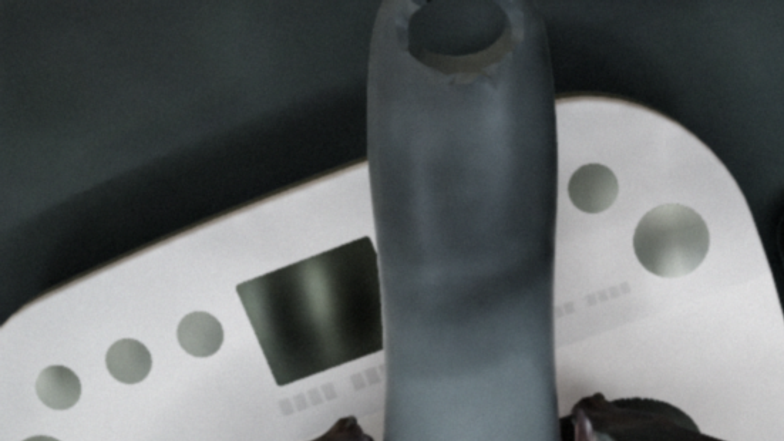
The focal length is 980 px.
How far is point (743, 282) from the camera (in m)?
0.174
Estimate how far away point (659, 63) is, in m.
0.191
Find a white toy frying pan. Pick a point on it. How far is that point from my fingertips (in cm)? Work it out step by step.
Where the fingertips would meet: pixel (473, 432), depth ≈ 14.8 cm
White toy frying pan: pixel (497, 235), depth ≈ 11.2 cm
Forward = object depth - fingertip depth = 11.2 - 14.8 = -3.6 cm
Right of the fingertips ≈ 0.2 cm
Down from the fingertips ≈ -2.9 cm
Distance = √(forward² + right² + down²) = √((-3.6)² + 0.2² + (-2.9)²) = 4.6 cm
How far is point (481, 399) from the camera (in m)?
0.125
